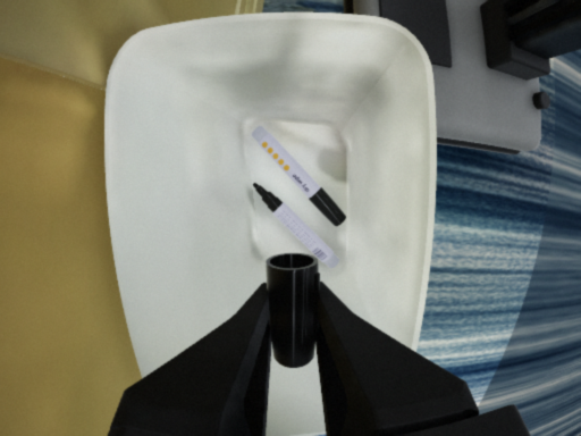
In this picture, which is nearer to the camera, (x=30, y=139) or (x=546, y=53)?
(x=30, y=139)

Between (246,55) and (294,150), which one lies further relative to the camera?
(294,150)

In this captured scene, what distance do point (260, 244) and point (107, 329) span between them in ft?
0.642

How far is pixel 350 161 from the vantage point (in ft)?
0.938

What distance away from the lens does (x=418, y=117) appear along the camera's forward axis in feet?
0.418

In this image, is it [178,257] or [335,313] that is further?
[178,257]

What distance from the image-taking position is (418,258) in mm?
136

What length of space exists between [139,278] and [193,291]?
0.199 feet

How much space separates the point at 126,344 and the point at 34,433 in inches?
3.69

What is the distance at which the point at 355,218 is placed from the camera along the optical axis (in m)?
0.266

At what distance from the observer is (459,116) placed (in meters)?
0.498

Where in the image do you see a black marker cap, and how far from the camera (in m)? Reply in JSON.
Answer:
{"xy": [286, 288], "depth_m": 0.095}

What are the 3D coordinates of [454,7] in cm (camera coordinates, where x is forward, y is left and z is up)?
(45.2, -34.1, 43.8)

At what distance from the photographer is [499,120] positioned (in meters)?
0.498

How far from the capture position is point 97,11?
3.66 inches

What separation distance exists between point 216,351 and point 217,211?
186 millimetres

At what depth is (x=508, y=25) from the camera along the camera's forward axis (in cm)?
38.1

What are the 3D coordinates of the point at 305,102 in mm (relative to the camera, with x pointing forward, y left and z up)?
(223, -12, 90)
